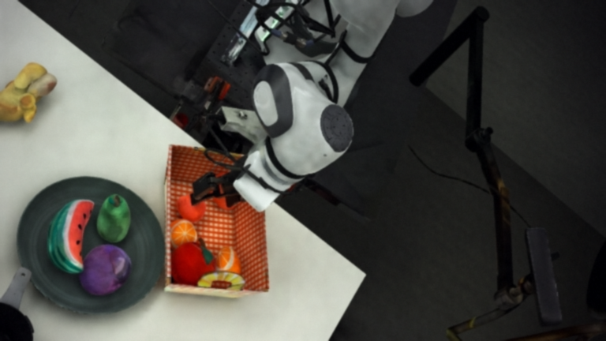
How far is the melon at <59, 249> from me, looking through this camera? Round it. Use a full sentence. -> The distance between the camera and the melon at <59, 249> comes out to 5 feet.
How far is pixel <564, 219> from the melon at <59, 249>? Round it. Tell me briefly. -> Straight-line distance, pixel <564, 219> to the melon at <59, 249>: 7 feet.
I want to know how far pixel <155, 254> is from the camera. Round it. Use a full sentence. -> The camera sees pixel <155, 254> at a depth of 5 feet.
